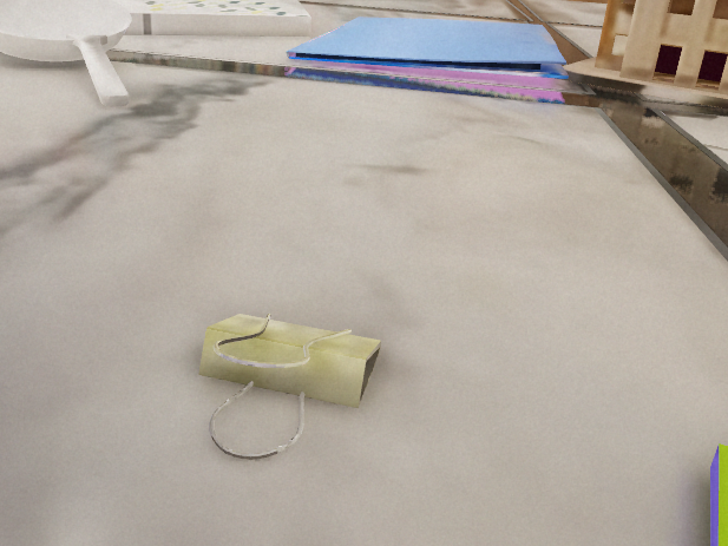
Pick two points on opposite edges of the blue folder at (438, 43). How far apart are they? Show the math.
Real size: about 23.1 cm
Endpoints: (321, 35), (560, 52)
Size in the image = sqrt((560 - 321)^2 + (52 - 35)^2) = 240 px
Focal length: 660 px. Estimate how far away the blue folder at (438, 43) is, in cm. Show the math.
Depth = focal length * real size / size in the image = 660 * 23.1 / 240 = 63.5 cm
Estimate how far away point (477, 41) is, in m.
0.622
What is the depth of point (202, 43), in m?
0.607
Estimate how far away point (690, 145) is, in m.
0.389
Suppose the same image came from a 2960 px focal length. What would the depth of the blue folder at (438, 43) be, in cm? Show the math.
Depth = focal length * real size / size in the image = 2960 * 23.1 / 240 = 284.9 cm
